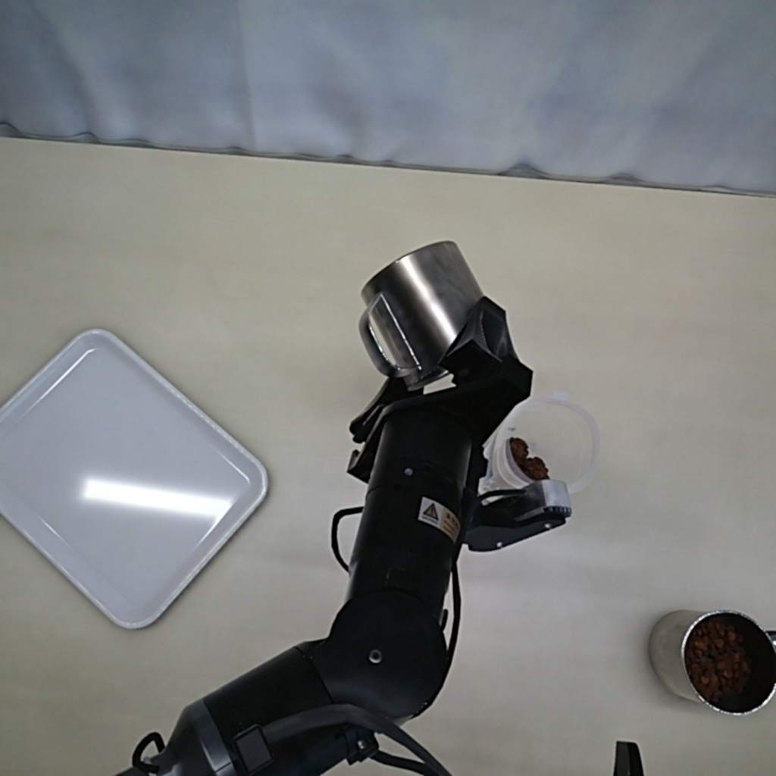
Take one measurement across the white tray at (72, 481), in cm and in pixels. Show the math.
Real span ~ 26.1 cm
Edge pixels: (18, 391), (208, 561)
Span in the image = sqrt((208 - 18)**2 + (561 - 391)**2) = 255 px
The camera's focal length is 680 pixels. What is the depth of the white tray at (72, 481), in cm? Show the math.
Depth = focal length * real span / span in the image = 680 * 26.1 / 255 = 69.6 cm
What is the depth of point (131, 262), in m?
0.74
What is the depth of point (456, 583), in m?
0.37
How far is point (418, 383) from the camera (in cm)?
50.9
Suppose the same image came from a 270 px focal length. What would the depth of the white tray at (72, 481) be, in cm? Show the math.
Depth = focal length * real span / span in the image = 270 * 26.1 / 255 = 27.6 cm
